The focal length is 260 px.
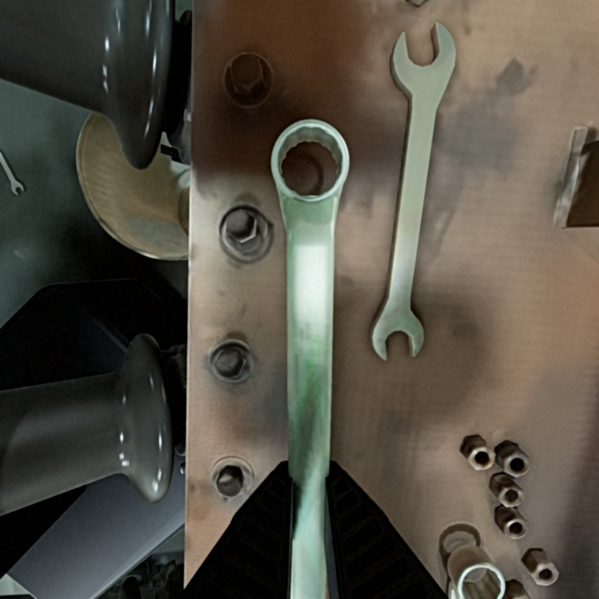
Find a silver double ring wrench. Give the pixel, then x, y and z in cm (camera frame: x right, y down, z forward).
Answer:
(459, 558), at (9.1, 14.7, 14.6)

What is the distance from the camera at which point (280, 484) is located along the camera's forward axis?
84 millimetres

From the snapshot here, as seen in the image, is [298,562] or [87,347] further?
[87,347]

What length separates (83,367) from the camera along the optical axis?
0.52 metres

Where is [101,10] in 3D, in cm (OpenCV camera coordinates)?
(-10.4, -15.2, 13.5)

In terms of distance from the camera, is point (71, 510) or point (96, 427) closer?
point (96, 427)

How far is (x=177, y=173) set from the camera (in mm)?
706

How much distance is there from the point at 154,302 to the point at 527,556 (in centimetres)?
77.3

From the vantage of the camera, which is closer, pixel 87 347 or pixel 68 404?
pixel 68 404

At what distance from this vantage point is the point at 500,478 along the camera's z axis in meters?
0.15

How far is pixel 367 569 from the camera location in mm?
63

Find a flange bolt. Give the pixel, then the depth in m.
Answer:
(232, 486), 0.146 m

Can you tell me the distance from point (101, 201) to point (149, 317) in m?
0.27

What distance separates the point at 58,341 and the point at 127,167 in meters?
0.39

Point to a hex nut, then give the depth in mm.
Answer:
(507, 515), 151 mm

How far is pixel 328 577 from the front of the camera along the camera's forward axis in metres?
0.08

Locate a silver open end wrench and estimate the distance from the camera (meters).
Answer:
(419, 130), 0.124 meters

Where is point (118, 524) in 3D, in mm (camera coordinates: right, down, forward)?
(-401, 499, 571)

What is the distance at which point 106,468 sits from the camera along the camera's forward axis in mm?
173

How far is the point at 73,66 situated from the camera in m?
0.14

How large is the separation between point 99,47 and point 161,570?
0.45 m
